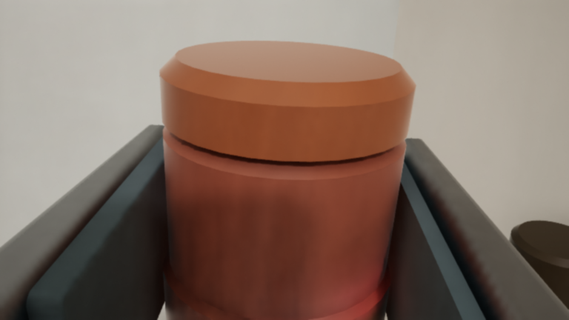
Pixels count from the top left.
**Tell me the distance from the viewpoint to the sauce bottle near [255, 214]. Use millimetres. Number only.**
50

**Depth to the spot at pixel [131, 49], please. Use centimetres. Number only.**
24.1

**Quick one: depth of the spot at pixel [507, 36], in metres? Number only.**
0.219

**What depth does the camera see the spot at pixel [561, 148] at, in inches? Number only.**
7.9

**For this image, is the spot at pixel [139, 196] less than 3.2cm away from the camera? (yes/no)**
No.

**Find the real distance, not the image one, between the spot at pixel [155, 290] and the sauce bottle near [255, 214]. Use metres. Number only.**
0.024

